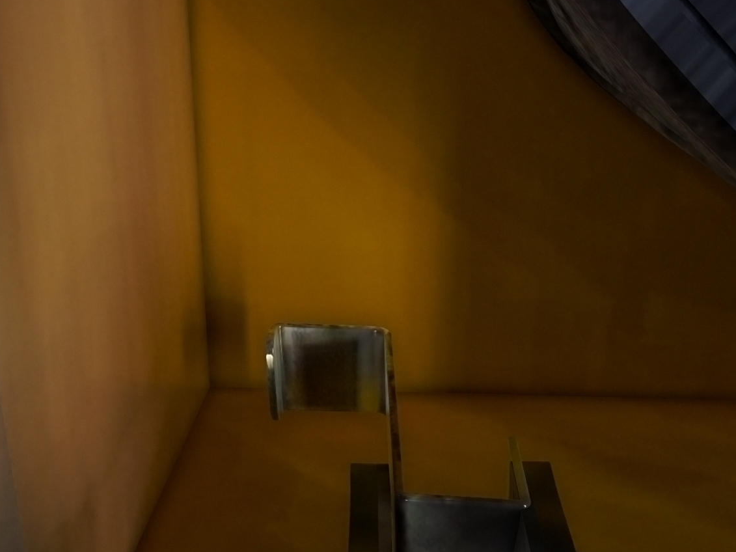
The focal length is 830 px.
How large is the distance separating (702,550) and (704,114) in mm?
97

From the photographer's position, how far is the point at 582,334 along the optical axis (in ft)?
0.777

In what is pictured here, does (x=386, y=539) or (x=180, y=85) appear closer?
(x=386, y=539)

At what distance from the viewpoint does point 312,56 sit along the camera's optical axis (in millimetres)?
210

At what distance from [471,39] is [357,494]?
11.8 centimetres

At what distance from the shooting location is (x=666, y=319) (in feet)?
0.768

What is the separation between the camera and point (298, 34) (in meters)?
0.208

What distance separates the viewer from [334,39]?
208 millimetres

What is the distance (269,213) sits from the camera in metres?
0.227

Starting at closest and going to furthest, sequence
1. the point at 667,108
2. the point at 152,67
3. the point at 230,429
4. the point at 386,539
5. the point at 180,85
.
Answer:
the point at 386,539 < the point at 667,108 < the point at 152,67 < the point at 180,85 < the point at 230,429

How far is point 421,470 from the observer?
21.0 centimetres

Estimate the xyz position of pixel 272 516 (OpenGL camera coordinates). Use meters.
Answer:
(-0.022, -0.055, -0.194)

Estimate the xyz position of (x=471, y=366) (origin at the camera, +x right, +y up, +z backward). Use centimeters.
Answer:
(3.0, -2.6, -24.2)

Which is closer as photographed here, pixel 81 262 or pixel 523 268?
pixel 81 262

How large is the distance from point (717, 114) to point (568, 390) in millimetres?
115

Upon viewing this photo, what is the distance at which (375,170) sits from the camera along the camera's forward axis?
0.221 metres

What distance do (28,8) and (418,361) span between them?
0.151m

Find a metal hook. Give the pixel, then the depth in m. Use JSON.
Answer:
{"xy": [483, 538], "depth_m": 0.145}
